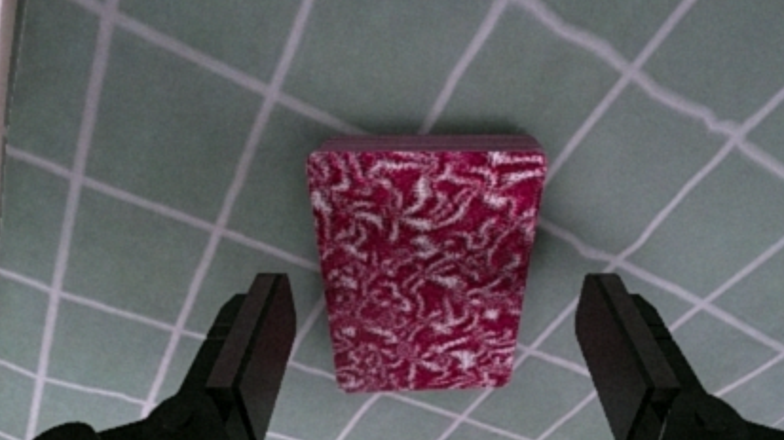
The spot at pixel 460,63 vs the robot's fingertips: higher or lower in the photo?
The spot at pixel 460,63 is higher in the photo.
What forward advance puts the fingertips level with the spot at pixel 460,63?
I'd say 0.8 inches.
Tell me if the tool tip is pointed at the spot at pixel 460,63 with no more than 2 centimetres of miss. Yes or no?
no
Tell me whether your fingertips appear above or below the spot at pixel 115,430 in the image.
The fingertips appear above the spot at pixel 115,430 in the image.
